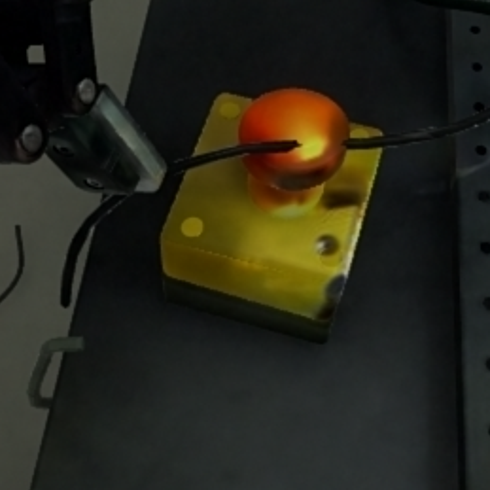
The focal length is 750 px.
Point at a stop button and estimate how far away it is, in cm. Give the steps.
Position in the image: (241, 210)
Opposite edges: (183, 181), (359, 229)
Size in the image = √((359 − 183)² + (229 − 181)²) = 182 px
Actual size ≈ 6.9 cm
Distance from the camera = focal length × actual size / size in the image = 750 × 6.9 / 182 = 28.4 cm
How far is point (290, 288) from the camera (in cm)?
27.4
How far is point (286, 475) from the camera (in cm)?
28.0
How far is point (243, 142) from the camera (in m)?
0.26
